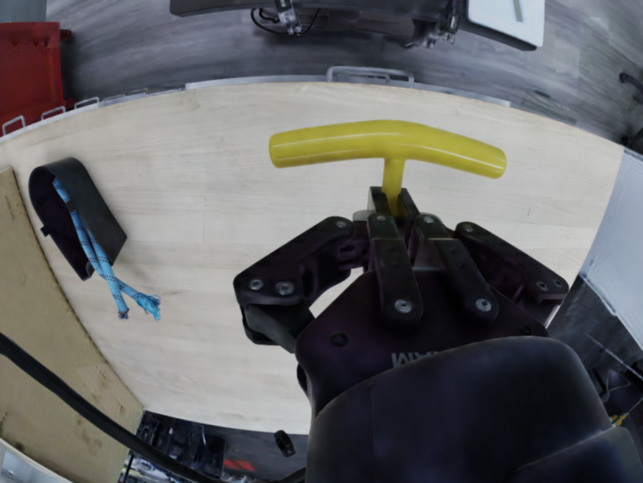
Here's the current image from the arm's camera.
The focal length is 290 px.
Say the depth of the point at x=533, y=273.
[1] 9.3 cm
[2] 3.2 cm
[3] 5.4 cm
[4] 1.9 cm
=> 1
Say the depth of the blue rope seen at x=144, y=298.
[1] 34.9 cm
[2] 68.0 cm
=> 1
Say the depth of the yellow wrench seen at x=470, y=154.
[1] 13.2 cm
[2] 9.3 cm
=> 1
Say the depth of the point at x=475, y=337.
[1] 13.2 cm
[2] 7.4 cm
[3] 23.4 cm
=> 2
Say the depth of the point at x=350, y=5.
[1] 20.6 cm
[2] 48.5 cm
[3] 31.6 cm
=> 3
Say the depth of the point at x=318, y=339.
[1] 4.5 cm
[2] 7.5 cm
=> 2
